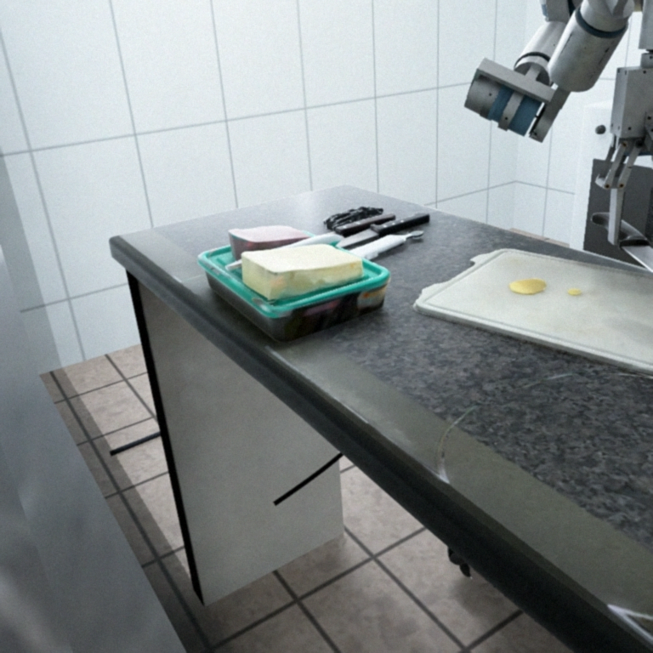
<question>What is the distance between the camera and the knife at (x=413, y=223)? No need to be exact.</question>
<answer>119 centimeters</answer>
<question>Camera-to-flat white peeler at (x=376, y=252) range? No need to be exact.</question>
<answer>106 centimeters</answer>
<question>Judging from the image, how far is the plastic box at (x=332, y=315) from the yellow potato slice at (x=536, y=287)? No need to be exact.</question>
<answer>29 centimeters</answer>
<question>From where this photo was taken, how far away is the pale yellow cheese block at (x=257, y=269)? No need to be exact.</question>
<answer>83 centimeters</answer>
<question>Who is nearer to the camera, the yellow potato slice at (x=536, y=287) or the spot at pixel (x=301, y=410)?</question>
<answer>The spot at pixel (x=301, y=410)</answer>
